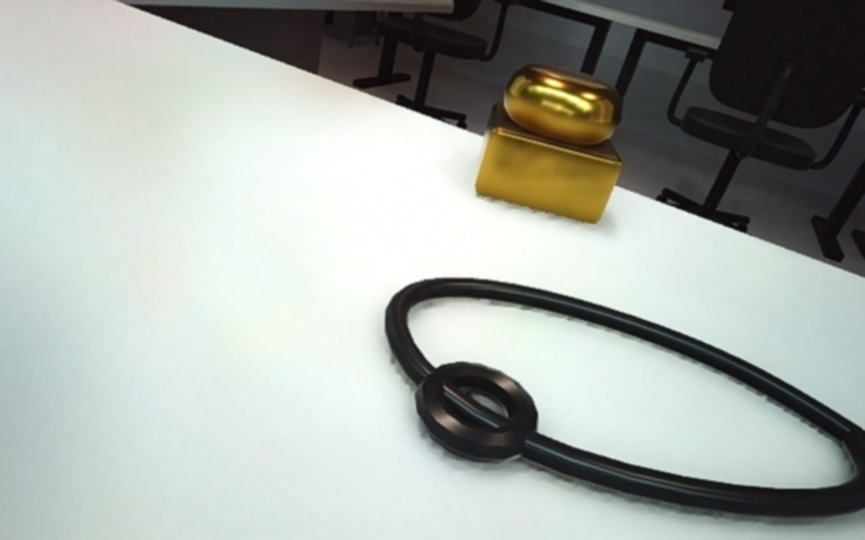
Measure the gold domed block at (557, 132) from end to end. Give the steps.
Physical span ≈ 5.4 cm
Edges: (537, 210), (574, 70)
Span in pixels = √((574 − 537)² + (210 − 70)²) = 145 px
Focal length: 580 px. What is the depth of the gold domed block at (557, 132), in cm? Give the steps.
Distance from the camera = focal length × physical span / span in pixels = 580 × 5.4 / 145 = 21.6 cm
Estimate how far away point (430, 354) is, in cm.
13.0
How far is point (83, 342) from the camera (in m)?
0.11
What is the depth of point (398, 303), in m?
0.13
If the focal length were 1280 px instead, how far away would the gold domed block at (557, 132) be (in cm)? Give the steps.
Distance from the camera = focal length × physical span / span in pixels = 1280 × 5.4 / 145 = 47.7 cm
